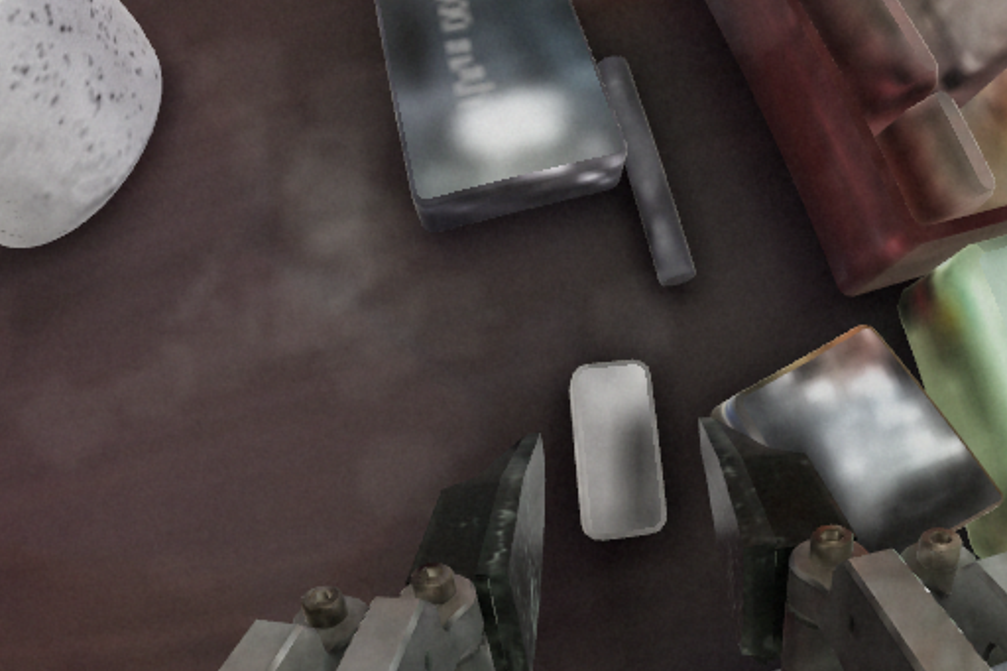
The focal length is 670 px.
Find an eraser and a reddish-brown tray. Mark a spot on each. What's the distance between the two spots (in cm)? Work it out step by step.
Eraser: pixel (608, 461), depth ≈ 15.1 cm
Reddish-brown tray: pixel (793, 54), depth ≈ 16.5 cm
Difference across the image ≈ 11.8 cm
Depth difference = 16.5 - 15.1 = 1.4 cm
Total distance = √(difference across the image² + depth difference²) = √(11.8² + 1.4²) = 11.9 cm
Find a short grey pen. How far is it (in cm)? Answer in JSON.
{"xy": [653, 213], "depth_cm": 17.3}
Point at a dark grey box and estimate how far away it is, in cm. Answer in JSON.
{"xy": [533, 79], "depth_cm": 17.2}
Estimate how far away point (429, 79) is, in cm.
17.1
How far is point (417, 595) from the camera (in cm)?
7.2
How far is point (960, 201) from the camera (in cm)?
13.7
